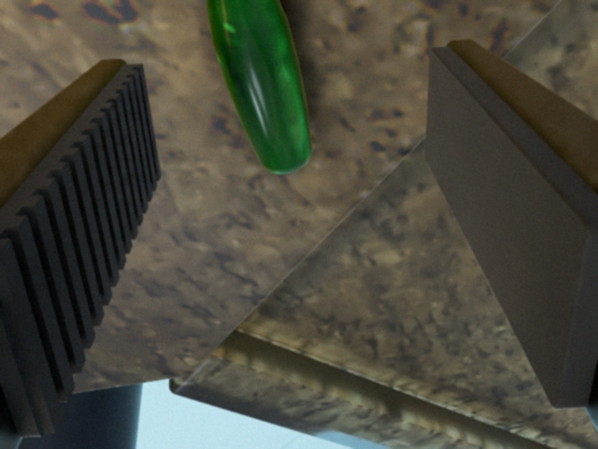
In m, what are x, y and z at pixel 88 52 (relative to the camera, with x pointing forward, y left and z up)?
(0.201, 0.066, 0.054)

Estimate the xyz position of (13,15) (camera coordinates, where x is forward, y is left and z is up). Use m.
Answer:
(0.191, 0.085, 0.062)

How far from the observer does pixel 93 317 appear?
0.249 feet

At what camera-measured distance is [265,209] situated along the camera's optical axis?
0.826ft

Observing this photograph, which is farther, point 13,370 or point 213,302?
point 213,302

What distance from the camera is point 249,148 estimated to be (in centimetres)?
23.1

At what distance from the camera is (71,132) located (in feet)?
0.254

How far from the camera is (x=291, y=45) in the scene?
188 mm

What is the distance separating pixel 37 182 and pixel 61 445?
2.020ft

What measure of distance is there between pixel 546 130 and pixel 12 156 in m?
0.057

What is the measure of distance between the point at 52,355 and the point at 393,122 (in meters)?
0.183

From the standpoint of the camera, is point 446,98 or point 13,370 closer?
point 13,370

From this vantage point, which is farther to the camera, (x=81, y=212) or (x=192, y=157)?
(x=192, y=157)

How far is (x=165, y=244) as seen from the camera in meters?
0.260

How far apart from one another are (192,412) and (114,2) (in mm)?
1863

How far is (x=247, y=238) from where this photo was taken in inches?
10.30

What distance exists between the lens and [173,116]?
220 millimetres
